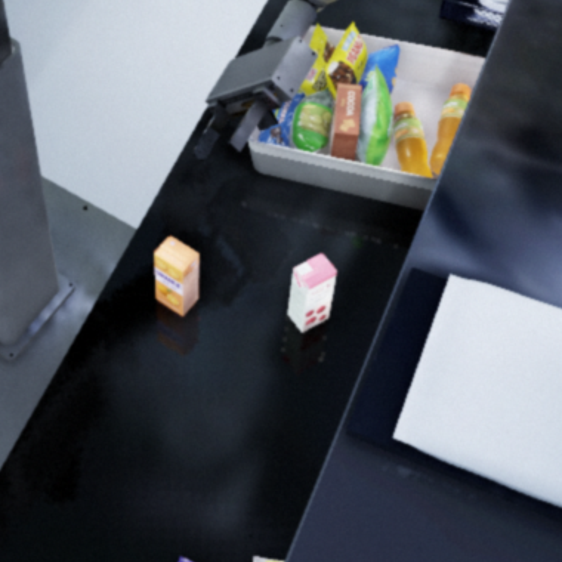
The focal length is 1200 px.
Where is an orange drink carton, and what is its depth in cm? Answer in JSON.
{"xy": [172, 253], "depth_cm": 162.1}
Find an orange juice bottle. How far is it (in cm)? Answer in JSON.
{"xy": [413, 141], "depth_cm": 180.1}
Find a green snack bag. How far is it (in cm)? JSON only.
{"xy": [376, 151], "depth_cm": 172.4}
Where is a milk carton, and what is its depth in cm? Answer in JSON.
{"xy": [306, 290], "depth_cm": 158.6}
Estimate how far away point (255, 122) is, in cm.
163.6
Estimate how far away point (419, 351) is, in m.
1.18
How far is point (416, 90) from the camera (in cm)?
192.1
